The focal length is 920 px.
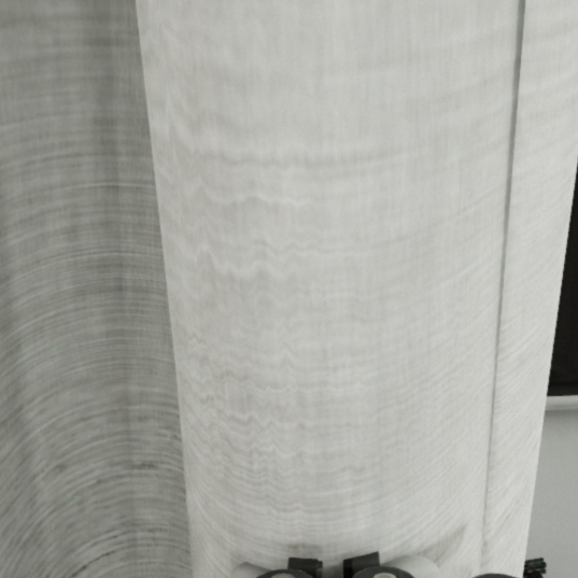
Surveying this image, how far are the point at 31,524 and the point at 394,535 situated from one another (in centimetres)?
13.6

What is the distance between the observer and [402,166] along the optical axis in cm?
15.0

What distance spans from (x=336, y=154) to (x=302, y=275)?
2.1 cm

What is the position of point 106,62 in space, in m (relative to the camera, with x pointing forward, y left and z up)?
(0.248, 0.049, 0.061)

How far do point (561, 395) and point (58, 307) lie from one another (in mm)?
1342

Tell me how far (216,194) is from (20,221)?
0.377ft

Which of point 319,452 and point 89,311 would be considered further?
point 89,311

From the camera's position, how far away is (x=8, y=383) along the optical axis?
25.4 cm

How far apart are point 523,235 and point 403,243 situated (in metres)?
0.042

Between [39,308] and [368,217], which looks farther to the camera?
[39,308]

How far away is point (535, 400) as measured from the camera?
0.221 m

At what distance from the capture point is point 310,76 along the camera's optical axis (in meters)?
0.138

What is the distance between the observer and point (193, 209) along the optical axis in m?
0.157

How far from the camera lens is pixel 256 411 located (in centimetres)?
16.6

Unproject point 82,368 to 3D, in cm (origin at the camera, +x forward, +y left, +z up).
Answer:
(28.0, 6.2, -2.4)

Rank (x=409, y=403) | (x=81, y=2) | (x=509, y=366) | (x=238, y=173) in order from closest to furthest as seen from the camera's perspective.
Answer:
1. (x=238, y=173)
2. (x=409, y=403)
3. (x=509, y=366)
4. (x=81, y=2)

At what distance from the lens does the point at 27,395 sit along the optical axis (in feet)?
0.868

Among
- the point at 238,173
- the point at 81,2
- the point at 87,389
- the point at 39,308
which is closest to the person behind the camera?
the point at 238,173

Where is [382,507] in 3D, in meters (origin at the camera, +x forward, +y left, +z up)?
(0.176, -0.018, -0.042)

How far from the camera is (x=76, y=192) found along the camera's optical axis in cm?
26.0

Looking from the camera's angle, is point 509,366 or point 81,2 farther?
point 81,2

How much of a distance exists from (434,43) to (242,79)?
1.25 inches

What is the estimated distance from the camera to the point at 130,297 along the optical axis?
0.275 metres
